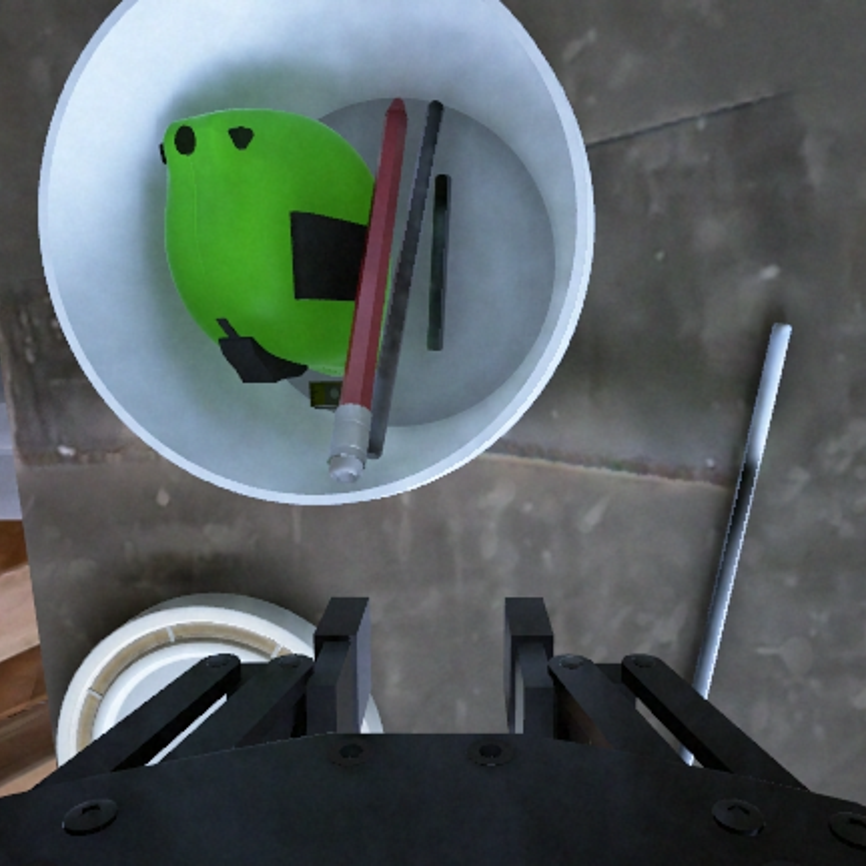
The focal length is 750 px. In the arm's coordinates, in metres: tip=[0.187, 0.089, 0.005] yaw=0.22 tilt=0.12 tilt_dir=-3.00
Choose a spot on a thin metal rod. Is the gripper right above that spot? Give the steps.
Thin metal rod: pixel (389, 361)
Where the gripper would land: (485, 511)
Offset right in the picture ≈ -0.020 m
Offset up in the picture ≈ 0.049 m
Picture right, in the arm's axes = (cos(yaw), sin(yaw)) = (cos(0.22), sin(0.22)) = (0.976, 0.218)
Picture up, in the arm's axes = (-sin(yaw), cos(yaw)) = (-0.218, 0.976)
Move = offset right · picture right + offset up · picture up = -0.020 · (0.976, 0.218) + 0.049 · (-0.218, 0.976) = (-0.030, 0.043) m
Goal = tip + move = (0.187, 0.089) + (-0.030, 0.043) = (0.157, 0.132) m
Distance to move = √((-0.030)² + 0.043²) = 0.052 m
Lined up (within 0.02 m)? 0.052 ≥ 0.02, so no
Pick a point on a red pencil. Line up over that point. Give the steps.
Red pencil: pixel (357, 419)
Where the gripper would land: (485, 511)
Offset right in the picture ≈ -0.020 m
Offset up in the picture ≈ 0.038 m
Picture right, in the arm's axes = (cos(yaw), sin(yaw)) = (cos(0.22), sin(0.22)) = (0.976, 0.218)
Picture up, in the arm's axes = (-sin(yaw), cos(yaw)) = (-0.218, 0.976)
Move = offset right · picture right + offset up · picture up = -0.020 · (0.976, 0.218) + 0.038 · (-0.218, 0.976) = (-0.028, 0.033) m
Goal = tip + move = (0.187, 0.089) + (-0.028, 0.033) = (0.159, 0.122) m
Distance to move = √((-0.028)² + 0.033²) = 0.043 m
Already lined up (within 0.02 m)? 0.043 ≥ 0.02, so no
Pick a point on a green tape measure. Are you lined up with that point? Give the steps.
Green tape measure: pixel (229, 239)
Where the gripper would land: (485, 511)
Offset right in the picture ≈ -0.052 m
Offset up in the picture ≈ 0.077 m
Picture right, in the arm's axes = (cos(yaw), sin(yaw)) = (cos(0.22), sin(0.22)) = (0.976, 0.218)
Picture up, in the arm's axes = (-sin(yaw), cos(yaw)) = (-0.218, 0.976)
Move = offset right · picture right + offset up · picture up = -0.052 · (0.976, 0.218) + 0.077 · (-0.218, 0.976) = (-0.068, 0.064) m
Goal = tip + move = (0.187, 0.089) + (-0.068, 0.064) = (0.119, 0.153) m
Distance to move = √((-0.068)² + 0.064²) = 0.093 m
Lined up (within 0.02 m)? 0.093 ≥ 0.02, so no
